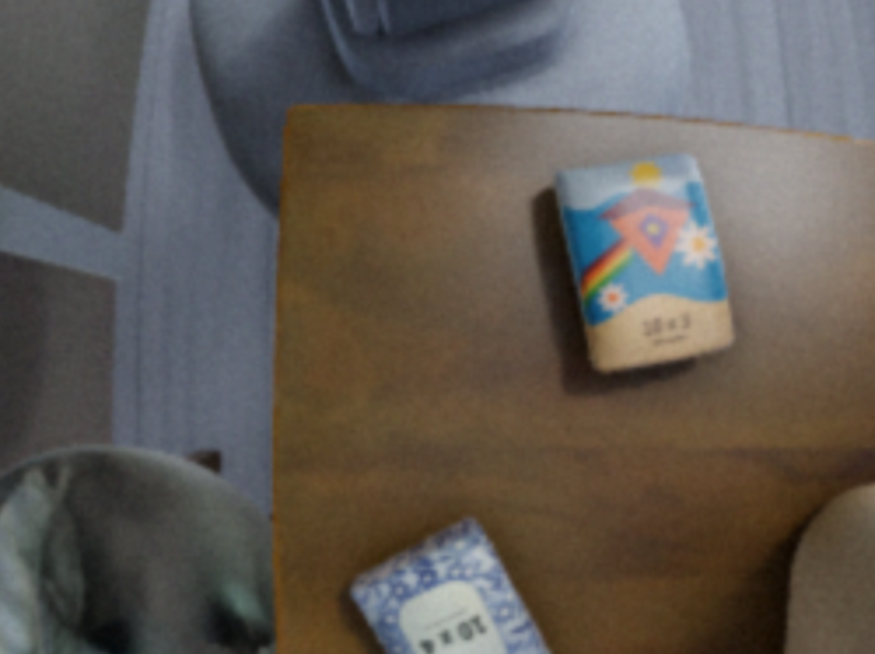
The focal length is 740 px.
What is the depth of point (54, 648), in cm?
40.5
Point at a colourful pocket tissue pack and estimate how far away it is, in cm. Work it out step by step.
Pixel: (628, 253)
Opposite edges: (624, 161), (667, 362)
Size in pixels = √((667 - 624)² + (362 - 161)²) = 206 px
True size ≈ 6.7 cm
Depth = focal length · true size / size in pixels = 740 · 6.7 / 206 = 24.1 cm
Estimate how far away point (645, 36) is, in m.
0.73
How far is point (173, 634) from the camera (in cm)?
33.5
